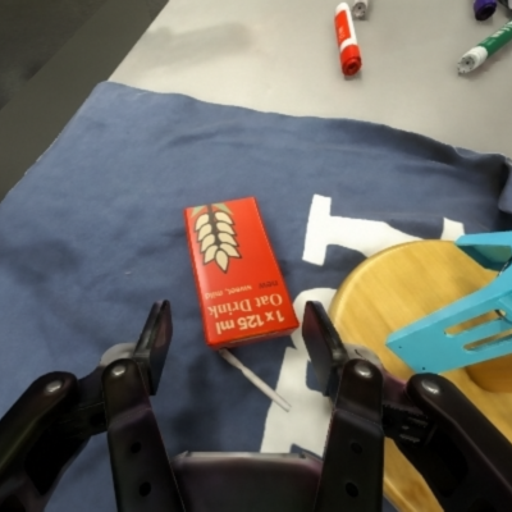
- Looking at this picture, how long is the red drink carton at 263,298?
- 87 millimetres.
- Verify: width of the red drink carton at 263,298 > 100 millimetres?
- No.
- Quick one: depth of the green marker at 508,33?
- 280 millimetres.
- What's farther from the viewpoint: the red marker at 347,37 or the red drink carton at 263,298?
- The red marker.
